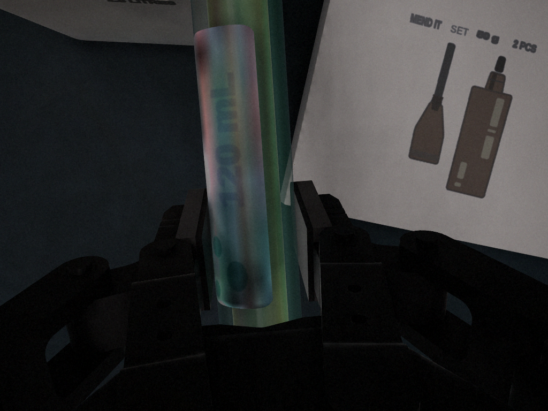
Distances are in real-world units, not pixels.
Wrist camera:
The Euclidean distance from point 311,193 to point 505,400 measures 7 cm.
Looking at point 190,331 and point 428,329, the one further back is point 428,329.
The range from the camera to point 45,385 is 10 cm.
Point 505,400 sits 10 cm from the camera.
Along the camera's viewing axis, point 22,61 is 34 cm out.
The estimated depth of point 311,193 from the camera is 15 cm.
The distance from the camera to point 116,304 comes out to 11 cm.
